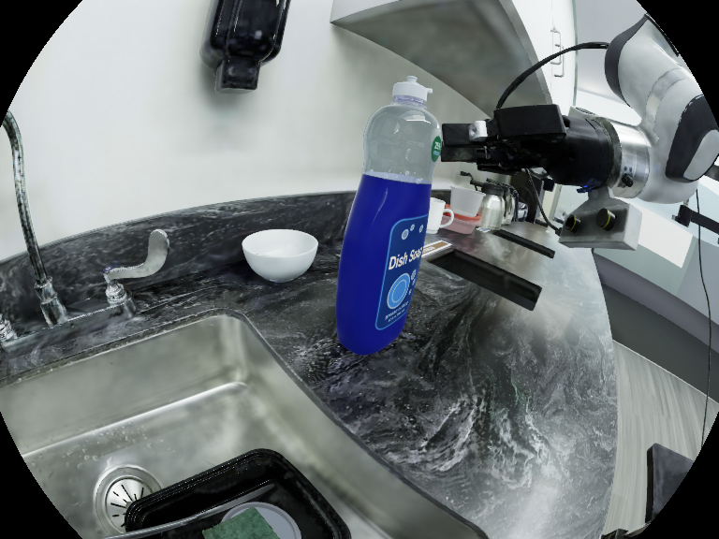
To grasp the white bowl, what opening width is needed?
10.4 cm wide.
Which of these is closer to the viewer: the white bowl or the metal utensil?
Pretty sure it's the metal utensil.
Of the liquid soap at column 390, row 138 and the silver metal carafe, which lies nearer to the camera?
The liquid soap is nearer.
